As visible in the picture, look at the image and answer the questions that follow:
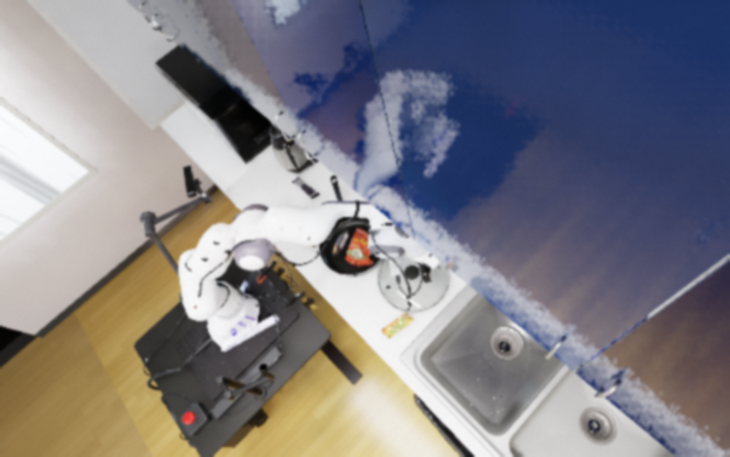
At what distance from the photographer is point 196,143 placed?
7.324 feet

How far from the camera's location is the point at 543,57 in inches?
14.50

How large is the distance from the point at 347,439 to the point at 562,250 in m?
2.015

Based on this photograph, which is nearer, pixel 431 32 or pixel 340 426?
pixel 431 32

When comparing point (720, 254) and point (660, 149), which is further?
point (720, 254)

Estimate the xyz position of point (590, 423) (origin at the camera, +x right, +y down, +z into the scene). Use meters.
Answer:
(0.779, 0.670, 1.489)

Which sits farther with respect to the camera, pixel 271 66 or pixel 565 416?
pixel 565 416

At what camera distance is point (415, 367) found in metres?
1.508

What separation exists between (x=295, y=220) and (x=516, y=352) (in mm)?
970

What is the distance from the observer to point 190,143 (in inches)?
88.22

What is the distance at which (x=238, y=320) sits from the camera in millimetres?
1642

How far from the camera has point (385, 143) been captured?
2.560 ft

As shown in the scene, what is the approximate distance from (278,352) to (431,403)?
2.002ft

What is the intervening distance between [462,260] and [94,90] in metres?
2.195

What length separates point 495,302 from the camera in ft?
3.147

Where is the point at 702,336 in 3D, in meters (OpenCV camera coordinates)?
(0.373, 0.119, 0.478)

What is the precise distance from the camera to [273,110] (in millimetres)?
1270

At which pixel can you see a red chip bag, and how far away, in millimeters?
(358, 244), 1715 millimeters
